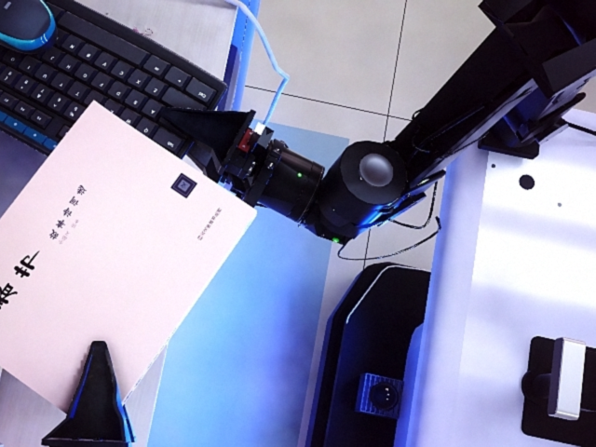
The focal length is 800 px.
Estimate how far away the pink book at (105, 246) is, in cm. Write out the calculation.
Real size: about 21.1 cm
Endpoints: (13, 375), (173, 153)
Size in pixels = sqrt((173 - 13)^2 + (375 - 153)^2) = 274 px
Depth = focal length * real size / size in pixels = 800 * 21.1 / 274 = 61.6 cm
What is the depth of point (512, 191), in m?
0.95
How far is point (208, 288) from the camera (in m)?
1.66
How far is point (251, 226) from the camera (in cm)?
169.3
